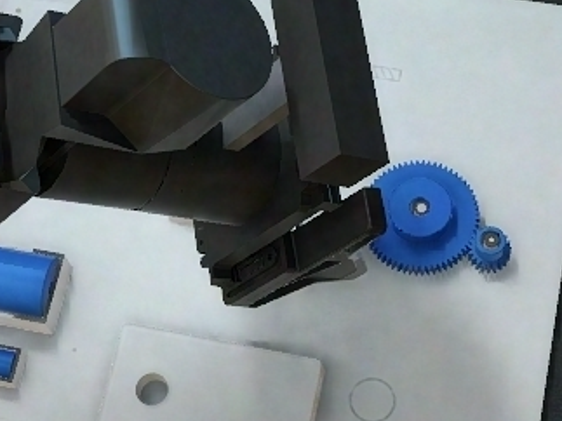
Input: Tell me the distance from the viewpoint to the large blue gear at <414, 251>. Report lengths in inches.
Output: 29.9
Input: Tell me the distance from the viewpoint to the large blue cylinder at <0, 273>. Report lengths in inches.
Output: 29.4
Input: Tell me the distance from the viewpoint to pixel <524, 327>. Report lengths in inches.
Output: 29.6
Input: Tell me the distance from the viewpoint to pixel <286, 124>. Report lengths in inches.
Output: 24.8
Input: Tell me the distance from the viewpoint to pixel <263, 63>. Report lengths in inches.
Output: 21.6
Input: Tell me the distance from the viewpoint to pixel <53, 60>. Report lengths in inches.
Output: 21.5
